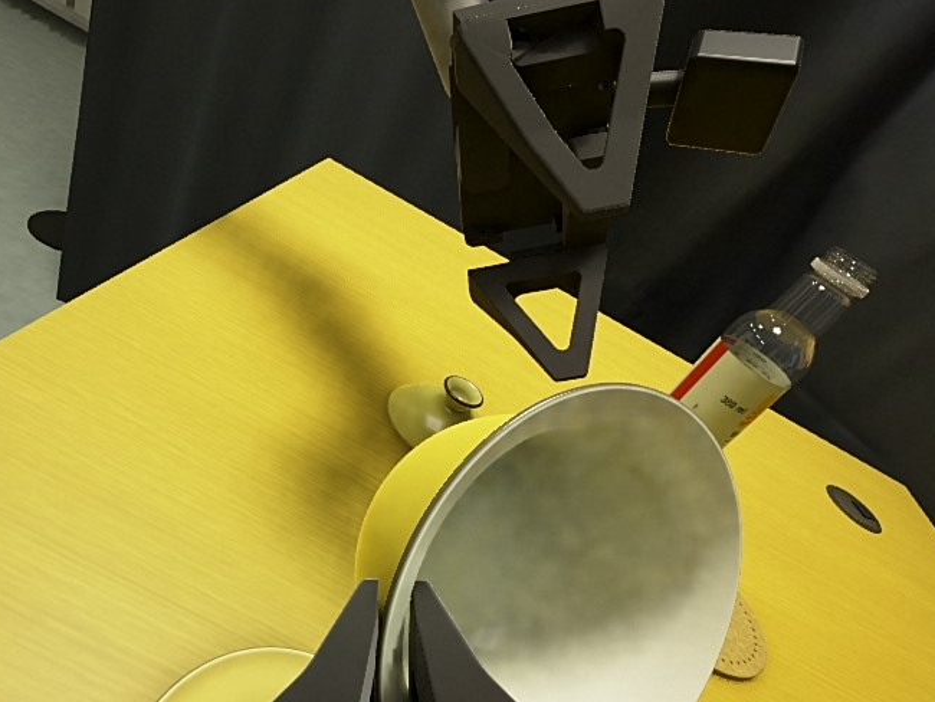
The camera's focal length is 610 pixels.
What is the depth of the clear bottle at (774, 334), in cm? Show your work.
Real span: about 5.6 cm
Opposite edges: (750, 310), (808, 369)
Apparent span = sqrt((808 - 750)^2 + (369 - 310)^2) = 83 px
Depth = focal length * real span / apparent span = 610 * 5.6 / 83 = 41.2 cm
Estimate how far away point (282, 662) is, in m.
0.217
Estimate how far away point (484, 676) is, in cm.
7.5
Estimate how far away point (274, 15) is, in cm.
100.4
